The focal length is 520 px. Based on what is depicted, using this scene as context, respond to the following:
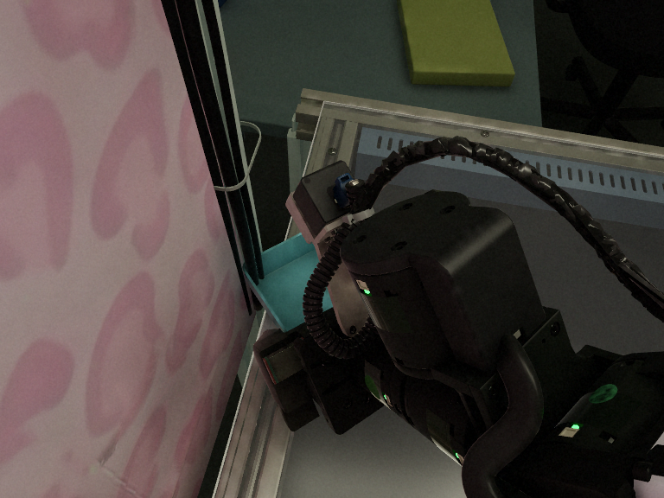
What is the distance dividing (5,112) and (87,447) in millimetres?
142

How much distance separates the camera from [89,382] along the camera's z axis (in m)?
0.22

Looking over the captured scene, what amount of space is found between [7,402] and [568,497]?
0.580 ft

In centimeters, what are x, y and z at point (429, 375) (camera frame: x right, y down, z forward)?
(3.9, 5.1, 20.7)

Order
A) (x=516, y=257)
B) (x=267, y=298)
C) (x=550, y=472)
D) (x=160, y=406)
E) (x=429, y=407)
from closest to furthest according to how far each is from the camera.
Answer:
(x=550, y=472) → (x=516, y=257) → (x=429, y=407) → (x=160, y=406) → (x=267, y=298)

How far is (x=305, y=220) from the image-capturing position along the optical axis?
0.30 meters

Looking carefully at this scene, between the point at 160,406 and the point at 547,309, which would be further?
the point at 160,406

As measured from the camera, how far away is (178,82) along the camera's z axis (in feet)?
0.82

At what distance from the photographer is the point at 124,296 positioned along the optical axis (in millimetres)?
234

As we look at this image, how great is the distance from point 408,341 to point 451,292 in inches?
1.49

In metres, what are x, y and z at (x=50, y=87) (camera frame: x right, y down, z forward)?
(-0.085, -0.049, 0.166)

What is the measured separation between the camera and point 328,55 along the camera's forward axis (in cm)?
77.7

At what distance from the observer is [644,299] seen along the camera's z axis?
211mm

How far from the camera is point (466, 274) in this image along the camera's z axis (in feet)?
0.56

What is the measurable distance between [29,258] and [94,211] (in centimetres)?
3.6

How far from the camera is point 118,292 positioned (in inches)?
9.01

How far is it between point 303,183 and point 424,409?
0.13 m

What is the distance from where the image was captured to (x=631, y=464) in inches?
5.58

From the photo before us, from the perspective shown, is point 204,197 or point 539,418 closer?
point 539,418

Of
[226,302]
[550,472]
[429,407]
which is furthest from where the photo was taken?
[226,302]

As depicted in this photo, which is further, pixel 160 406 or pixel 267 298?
pixel 267 298

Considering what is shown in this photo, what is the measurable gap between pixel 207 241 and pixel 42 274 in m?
0.15

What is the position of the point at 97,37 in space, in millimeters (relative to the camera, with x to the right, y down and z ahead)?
(-80, -72, 184)
